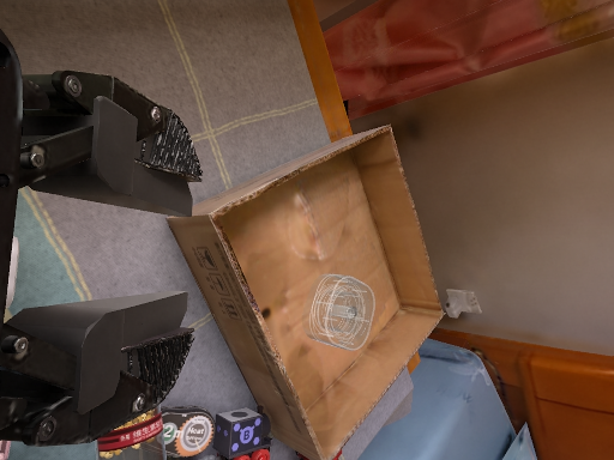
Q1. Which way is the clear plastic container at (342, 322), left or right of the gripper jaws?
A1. Right

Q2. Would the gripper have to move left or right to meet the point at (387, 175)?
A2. Right

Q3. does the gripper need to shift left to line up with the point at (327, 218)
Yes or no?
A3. No

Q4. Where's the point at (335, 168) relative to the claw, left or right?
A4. Right

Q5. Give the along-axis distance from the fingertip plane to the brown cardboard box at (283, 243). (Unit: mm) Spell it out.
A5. Two hundred three millimetres

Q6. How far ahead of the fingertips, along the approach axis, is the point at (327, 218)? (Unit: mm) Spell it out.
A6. Two hundred fifty-two millimetres

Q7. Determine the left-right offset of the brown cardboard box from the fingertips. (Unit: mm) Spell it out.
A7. Eight millimetres right

